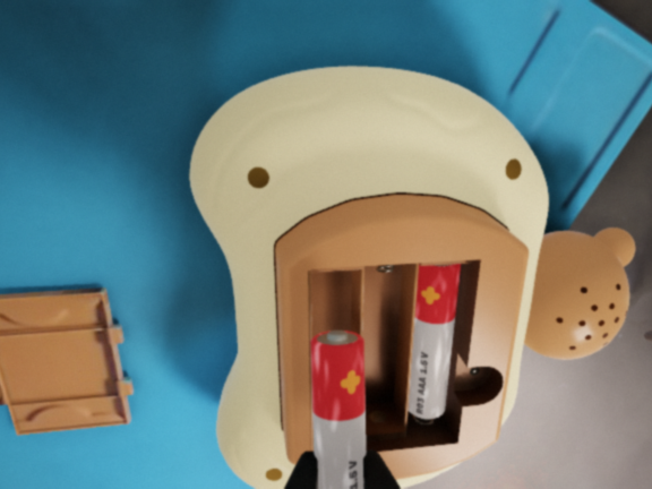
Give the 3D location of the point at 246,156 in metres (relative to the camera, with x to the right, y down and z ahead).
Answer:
(-0.017, -0.019, 0.106)

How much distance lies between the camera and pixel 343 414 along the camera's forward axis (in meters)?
0.09

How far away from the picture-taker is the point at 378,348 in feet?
0.43

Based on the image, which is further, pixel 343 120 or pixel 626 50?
pixel 626 50

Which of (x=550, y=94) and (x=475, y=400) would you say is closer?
(x=475, y=400)

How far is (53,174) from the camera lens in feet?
0.45

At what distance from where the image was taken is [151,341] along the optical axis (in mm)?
159

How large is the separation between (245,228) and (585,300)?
90 mm

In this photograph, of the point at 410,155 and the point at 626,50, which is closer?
the point at 410,155

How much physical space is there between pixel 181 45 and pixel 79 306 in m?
0.08

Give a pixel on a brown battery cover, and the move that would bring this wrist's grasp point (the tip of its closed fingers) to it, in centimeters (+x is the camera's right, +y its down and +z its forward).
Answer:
(40, 352), offset (-9.0, -1.5, 4.8)

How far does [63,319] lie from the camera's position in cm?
15.0

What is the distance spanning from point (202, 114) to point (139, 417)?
103 millimetres

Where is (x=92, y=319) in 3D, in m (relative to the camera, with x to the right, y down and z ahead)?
(-0.071, 0.023, 0.151)

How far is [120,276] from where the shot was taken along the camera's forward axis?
14.9cm

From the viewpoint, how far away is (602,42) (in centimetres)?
14.3

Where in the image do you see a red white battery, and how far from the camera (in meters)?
(344, 388), 0.093 meters

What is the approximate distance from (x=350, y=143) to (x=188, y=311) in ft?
0.27

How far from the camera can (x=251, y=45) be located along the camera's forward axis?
0.13m
